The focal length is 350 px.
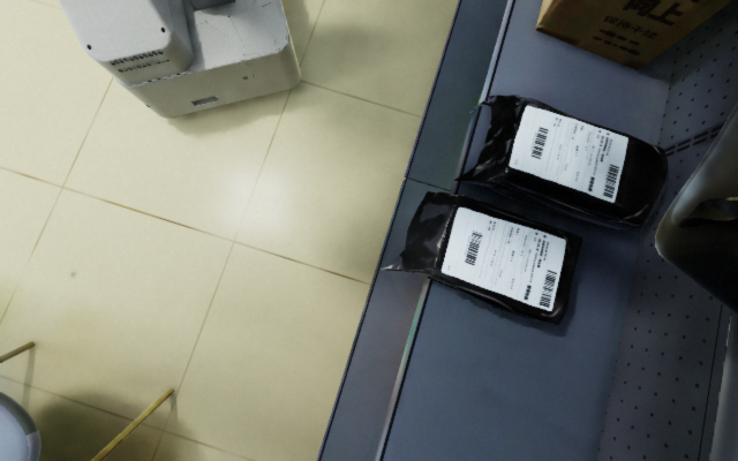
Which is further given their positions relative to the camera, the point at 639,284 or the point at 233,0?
the point at 233,0

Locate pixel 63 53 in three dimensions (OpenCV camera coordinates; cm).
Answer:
(-107.8, -62.6, 123.3)

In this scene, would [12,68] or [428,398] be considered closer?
[428,398]

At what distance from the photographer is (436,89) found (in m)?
1.055

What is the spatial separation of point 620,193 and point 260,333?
3.301 feet

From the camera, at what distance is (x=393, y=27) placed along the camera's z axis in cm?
126.9

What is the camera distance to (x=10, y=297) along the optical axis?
43.61 inches

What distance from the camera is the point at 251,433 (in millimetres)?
1061

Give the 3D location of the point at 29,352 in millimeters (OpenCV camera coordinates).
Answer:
(-1056, 378, 1085)

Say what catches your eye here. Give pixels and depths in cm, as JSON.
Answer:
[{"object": "black parcel", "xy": [506, 271], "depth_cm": 46.0}]

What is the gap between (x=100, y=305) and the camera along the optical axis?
110.9 centimetres

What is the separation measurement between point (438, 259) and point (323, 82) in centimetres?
98.6

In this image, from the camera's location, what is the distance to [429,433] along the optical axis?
0.481 meters

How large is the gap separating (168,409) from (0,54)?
4.473ft

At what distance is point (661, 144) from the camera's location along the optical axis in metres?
0.553

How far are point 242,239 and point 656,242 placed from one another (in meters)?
1.178

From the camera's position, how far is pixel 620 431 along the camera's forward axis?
18.26 inches

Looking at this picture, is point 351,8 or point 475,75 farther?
point 351,8
